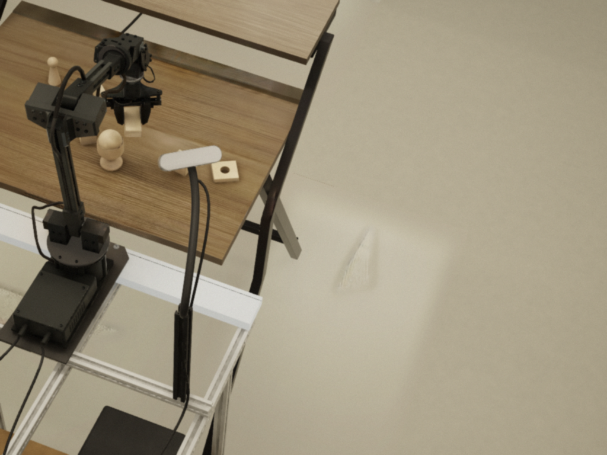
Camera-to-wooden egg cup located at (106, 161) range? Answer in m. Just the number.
1.95
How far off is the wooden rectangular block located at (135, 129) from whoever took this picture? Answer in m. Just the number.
1.85
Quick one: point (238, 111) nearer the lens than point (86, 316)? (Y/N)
N
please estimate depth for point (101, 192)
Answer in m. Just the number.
1.92
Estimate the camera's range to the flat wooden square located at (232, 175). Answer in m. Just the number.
1.96
